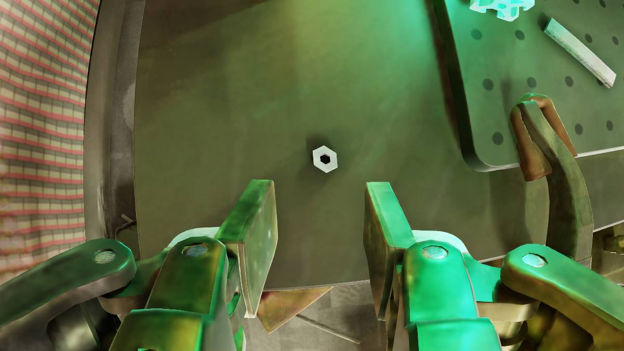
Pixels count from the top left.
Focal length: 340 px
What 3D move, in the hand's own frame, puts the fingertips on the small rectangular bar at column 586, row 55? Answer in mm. Right: 140 millimetres, up: 55 millimetres, forward: 55 millimetres.
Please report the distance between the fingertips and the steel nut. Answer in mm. Roughly 43 millimetres.
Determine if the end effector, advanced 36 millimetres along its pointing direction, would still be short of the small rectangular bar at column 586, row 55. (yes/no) Yes.
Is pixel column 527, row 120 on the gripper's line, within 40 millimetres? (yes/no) No.
